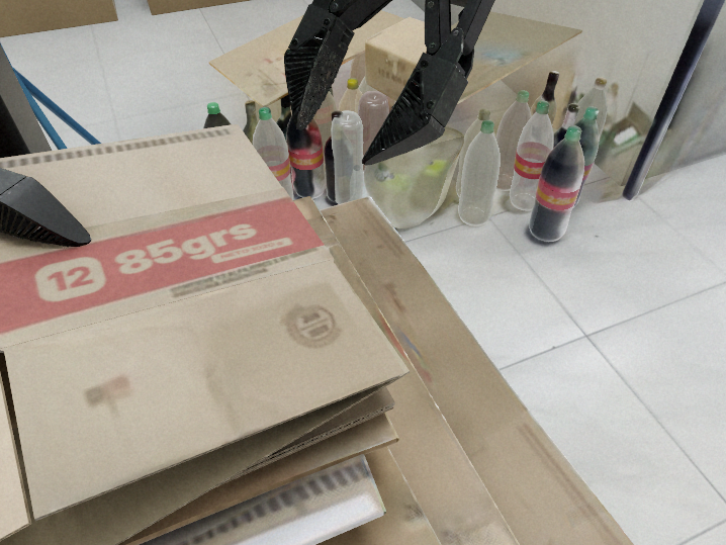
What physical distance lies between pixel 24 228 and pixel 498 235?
1.563 meters

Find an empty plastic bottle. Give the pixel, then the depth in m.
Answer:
(482,159), 1.619 m

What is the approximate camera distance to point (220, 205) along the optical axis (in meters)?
0.409

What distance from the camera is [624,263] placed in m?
1.702

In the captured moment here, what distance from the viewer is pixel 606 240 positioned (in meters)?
1.769

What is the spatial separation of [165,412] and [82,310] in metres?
0.083

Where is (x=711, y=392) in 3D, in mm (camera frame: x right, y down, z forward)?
(864, 298, 1406)

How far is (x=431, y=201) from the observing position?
1.744 meters

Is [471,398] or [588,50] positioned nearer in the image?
[471,398]

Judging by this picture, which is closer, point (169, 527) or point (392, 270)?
point (169, 527)

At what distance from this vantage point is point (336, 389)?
31.7 cm

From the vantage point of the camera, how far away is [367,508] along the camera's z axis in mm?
349

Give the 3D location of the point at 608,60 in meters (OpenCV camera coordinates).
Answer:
(0.786, -0.680, 1.832)

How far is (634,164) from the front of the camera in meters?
1.812

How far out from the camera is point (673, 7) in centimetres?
156.0

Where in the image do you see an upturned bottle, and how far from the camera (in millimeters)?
(353, 141), 1674 millimeters

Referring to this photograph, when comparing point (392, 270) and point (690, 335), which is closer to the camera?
point (392, 270)

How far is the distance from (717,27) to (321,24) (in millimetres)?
1657

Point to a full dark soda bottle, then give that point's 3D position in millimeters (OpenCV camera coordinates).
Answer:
(562,164), at (538, -291, 1539)

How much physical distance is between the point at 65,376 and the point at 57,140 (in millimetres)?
1437
